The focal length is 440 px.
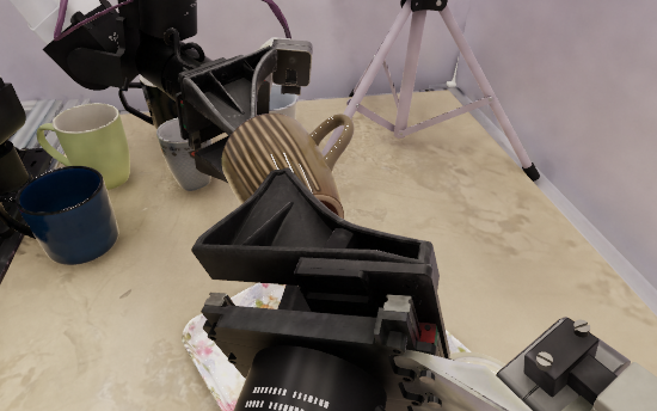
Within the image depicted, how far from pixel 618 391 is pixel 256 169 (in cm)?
19.9

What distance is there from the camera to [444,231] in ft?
1.90

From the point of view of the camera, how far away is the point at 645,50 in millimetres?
505

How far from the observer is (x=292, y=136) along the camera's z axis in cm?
27.9

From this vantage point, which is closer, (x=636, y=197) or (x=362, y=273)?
(x=362, y=273)

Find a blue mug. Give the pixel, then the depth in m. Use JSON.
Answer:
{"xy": [86, 212], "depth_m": 0.481}

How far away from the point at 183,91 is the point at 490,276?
38.8cm

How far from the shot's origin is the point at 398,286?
0.15 m

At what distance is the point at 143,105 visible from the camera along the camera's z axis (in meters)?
0.87

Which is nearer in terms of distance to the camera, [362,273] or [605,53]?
[362,273]

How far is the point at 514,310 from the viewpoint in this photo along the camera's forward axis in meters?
0.48

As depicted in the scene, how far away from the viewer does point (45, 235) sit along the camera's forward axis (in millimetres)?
479

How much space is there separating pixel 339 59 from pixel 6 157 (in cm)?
59.2

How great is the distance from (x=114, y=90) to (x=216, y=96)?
56.8 cm

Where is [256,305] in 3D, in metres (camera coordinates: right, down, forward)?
(-0.078, 0.107, 0.476)

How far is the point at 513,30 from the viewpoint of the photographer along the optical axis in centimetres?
74.1

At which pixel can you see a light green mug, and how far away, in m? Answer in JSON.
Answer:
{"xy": [77, 133], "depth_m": 0.553}

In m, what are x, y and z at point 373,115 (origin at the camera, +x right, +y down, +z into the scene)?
(0.066, -0.134, 0.659)

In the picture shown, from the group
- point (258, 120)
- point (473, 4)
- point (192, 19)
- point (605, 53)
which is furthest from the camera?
point (473, 4)
